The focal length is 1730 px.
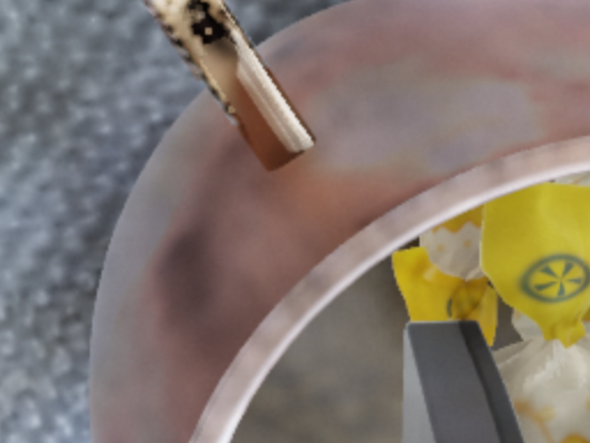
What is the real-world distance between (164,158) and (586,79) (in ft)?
0.187

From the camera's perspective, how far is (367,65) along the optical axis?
0.581ft

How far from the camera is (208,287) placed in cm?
16.5

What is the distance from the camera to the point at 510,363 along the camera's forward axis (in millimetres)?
165

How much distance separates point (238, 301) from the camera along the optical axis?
15.9cm

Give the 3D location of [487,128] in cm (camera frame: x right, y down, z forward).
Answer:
(1.7, -0.8, 15.7)

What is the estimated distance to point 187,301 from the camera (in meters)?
0.167

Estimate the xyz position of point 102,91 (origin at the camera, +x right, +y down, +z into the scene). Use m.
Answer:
(-0.027, -0.018, 0.243)

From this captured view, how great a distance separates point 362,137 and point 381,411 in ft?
0.341

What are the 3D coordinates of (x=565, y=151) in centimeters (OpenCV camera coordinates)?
(2.3, -0.6, 14.9)

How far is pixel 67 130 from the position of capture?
245 millimetres

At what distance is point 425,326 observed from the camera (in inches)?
6.59

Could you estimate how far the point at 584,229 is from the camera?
0.162m

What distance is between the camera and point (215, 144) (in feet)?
0.606
